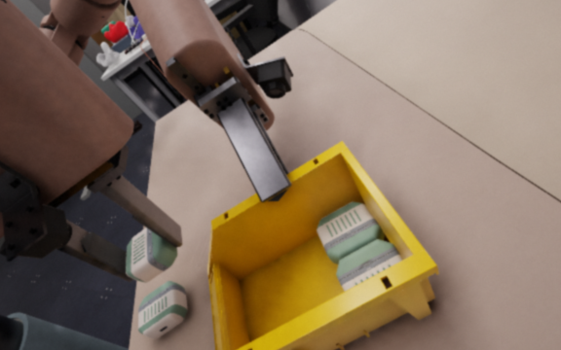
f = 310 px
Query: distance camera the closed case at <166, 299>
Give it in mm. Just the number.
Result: 301
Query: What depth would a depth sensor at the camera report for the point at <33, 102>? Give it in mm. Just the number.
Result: 170
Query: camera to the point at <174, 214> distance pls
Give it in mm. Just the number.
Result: 434
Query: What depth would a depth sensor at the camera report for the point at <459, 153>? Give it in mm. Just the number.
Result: 270
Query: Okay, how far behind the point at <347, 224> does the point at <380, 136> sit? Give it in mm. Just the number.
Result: 88
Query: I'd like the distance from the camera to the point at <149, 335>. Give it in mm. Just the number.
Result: 292
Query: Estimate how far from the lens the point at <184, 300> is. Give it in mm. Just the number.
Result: 308
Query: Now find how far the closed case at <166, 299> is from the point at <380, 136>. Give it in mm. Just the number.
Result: 276
